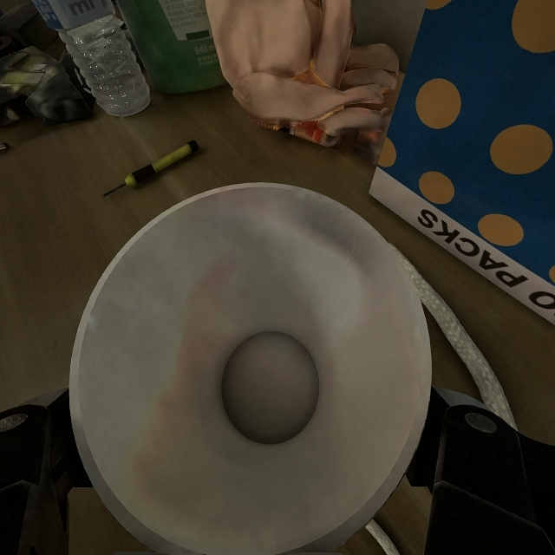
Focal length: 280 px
the depth at the surface at (120, 395)? (Unit: m)
0.072
Estimate the real-world distance between the white cup at (303, 397) and the yellow black screwdriver at (133, 180). (Unit: m)
0.259
0.14 m: is the clear water bottle at (96, 19) farther than that from the camera? Reply YES or NO.
YES
